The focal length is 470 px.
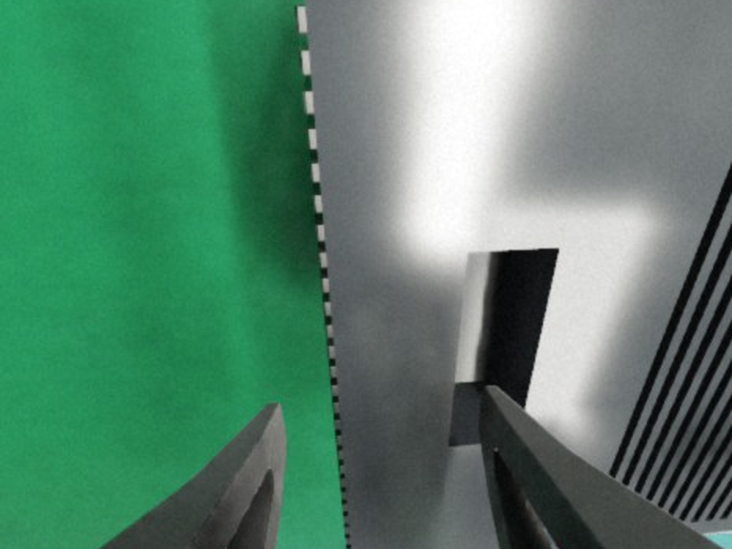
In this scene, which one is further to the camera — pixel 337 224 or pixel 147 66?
pixel 147 66

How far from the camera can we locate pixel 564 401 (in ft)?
0.410

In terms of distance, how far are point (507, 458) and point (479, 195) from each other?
0.170 feet

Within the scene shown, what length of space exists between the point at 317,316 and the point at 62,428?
0.206 meters

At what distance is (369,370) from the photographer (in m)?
0.114

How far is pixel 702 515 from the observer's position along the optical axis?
15.9cm

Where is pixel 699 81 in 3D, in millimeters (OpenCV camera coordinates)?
(61, -35, 86)

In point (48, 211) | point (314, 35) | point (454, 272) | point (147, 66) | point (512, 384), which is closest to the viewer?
point (314, 35)

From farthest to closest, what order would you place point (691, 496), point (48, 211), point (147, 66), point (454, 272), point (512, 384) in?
point (48, 211)
point (147, 66)
point (691, 496)
point (512, 384)
point (454, 272)

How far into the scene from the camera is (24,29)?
226 mm

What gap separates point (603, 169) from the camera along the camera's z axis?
0.093 meters

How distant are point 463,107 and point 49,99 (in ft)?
0.769

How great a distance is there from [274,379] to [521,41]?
29.3cm

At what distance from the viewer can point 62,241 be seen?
0.902ft

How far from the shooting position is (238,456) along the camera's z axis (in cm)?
8.4

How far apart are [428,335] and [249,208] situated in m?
0.188

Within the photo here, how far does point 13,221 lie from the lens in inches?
10.53

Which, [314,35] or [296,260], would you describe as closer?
[314,35]

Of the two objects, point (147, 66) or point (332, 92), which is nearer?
point (332, 92)

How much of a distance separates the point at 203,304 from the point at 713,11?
280 millimetres

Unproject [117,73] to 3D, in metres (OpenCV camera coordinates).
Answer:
(-0.117, -0.094, 0.236)

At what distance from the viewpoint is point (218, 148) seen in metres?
0.256

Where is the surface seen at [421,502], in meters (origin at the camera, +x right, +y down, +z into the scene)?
(0.017, 0.072, 0.142)
